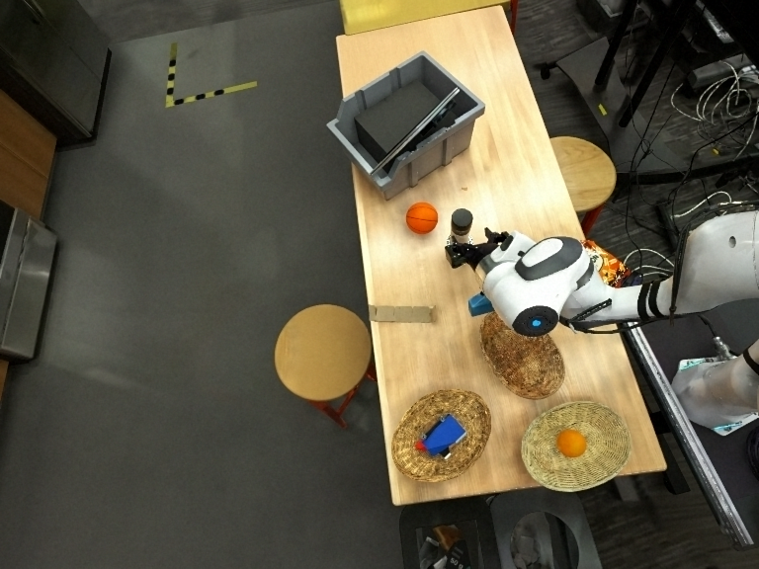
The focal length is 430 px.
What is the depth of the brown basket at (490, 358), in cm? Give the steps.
Actual size ≈ 19.6 cm
Edges: (480, 342), (564, 376)
Size in pixels = √((564 − 480)² + (376 − 342)²) = 91 px
Depth = focal length × actual size ÷ size in pixels = 430 × 19.6 ÷ 91 = 92.6 cm
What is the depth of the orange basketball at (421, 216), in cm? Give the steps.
Actual size ≈ 8.6 cm
Edges: (421, 201), (421, 234)
Size in pixels = 234 − 201 = 33 px
Depth = focal length × actual size ÷ size in pixels = 430 × 8.6 ÷ 33 = 112.1 cm
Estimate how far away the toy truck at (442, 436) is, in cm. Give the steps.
Actual size ≈ 8.7 cm
Edges: (429, 451), (457, 422)
Size in pixels = √((457 − 429)² + (451 − 422)²) = 40 px
Depth = focal length × actual size ÷ size in pixels = 430 × 8.7 ÷ 40 = 93.5 cm
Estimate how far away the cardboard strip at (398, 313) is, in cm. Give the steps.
Actual size ≈ 16.8 cm
Edges: (369, 313), (434, 314)
Size in pixels = √((434 − 369)² + (314 − 313)²) = 65 px
Depth = focal length × actual size ÷ size in pixels = 430 × 16.8 ÷ 65 = 111.1 cm
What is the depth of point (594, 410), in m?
0.947
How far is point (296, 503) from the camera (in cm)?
189.1
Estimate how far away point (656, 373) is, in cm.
106.8
